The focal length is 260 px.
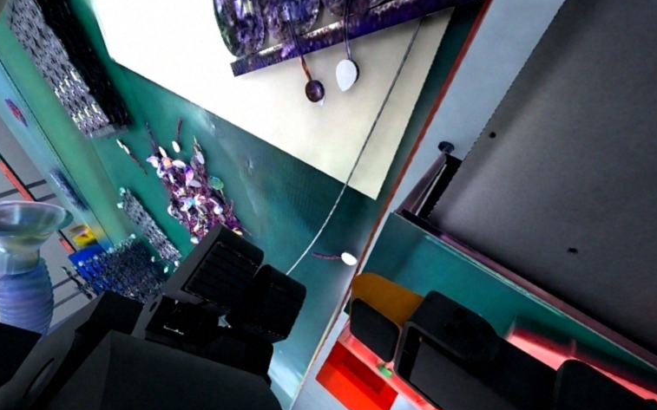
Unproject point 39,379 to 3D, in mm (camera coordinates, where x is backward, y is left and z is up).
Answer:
(-29, 33, -20)

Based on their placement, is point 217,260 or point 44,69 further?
point 44,69

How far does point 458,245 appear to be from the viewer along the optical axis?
0.500 m

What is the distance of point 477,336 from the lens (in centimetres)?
8.6

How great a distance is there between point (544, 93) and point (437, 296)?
388mm

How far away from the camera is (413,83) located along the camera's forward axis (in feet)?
0.255

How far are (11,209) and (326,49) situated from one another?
97.1 centimetres

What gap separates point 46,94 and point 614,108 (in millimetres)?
720

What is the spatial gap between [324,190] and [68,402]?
10.7 cm

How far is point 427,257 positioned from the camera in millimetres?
529

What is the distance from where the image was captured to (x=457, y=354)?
82mm

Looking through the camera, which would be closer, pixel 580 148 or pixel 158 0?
pixel 158 0

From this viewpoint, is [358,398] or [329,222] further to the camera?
[358,398]

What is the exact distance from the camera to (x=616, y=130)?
32.0 cm

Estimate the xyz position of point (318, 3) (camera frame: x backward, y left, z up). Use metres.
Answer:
(-0.079, 0.003, 0.062)

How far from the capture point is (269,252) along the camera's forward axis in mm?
191

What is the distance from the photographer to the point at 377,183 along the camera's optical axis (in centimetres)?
10.3
